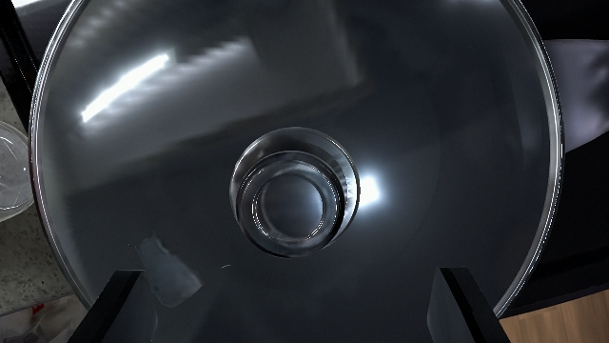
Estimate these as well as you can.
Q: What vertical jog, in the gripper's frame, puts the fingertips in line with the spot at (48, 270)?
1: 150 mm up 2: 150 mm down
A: 2: 150 mm down
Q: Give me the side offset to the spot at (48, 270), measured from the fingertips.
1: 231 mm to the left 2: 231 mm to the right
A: 1: 231 mm to the left
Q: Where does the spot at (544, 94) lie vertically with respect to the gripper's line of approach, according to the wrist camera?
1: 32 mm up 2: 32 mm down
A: 1: 32 mm up
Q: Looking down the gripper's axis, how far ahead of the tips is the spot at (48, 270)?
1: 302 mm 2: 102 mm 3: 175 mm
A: 3: 175 mm
